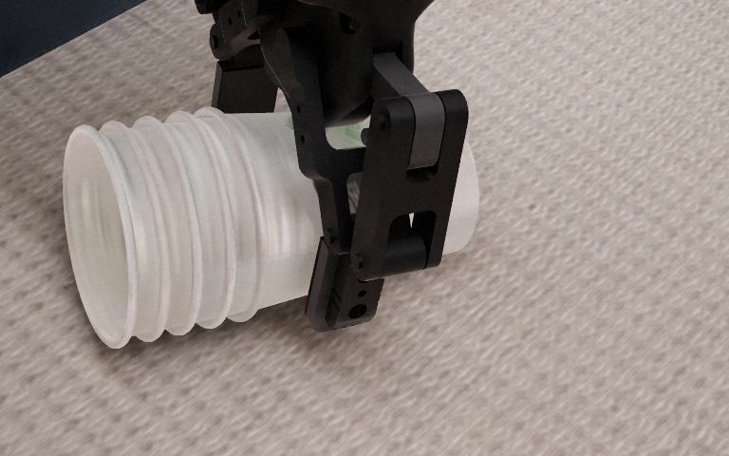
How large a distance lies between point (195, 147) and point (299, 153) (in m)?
0.04

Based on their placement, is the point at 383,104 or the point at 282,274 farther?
the point at 282,274

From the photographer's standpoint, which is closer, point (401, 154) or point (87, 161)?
point (401, 154)

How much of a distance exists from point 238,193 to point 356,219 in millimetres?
50

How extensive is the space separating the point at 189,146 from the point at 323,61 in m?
0.06

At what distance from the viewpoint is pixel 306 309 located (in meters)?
0.46

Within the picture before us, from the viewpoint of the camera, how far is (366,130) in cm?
39.4

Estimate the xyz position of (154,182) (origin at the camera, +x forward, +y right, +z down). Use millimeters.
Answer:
(431, -64, -14)

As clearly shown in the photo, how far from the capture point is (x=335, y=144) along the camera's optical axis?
0.46 m

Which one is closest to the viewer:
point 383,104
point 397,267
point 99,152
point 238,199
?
point 383,104

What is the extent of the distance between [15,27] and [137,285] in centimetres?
38.7

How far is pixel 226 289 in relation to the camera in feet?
1.46

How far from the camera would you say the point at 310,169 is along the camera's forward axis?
42.1 cm

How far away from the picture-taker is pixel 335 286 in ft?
1.45

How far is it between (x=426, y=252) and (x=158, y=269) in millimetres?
83

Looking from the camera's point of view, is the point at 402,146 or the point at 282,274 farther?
the point at 282,274

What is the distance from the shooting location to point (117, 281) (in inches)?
19.13

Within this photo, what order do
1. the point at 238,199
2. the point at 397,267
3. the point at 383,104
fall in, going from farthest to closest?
the point at 238,199, the point at 397,267, the point at 383,104

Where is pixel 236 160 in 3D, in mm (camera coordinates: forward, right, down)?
(447, -40, -21)

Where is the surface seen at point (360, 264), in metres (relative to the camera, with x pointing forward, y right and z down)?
(0.409, -0.001, 0.011)

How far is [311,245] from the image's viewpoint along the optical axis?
1.492 feet

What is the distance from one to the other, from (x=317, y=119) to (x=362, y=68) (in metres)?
0.03

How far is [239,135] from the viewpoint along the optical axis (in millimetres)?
449
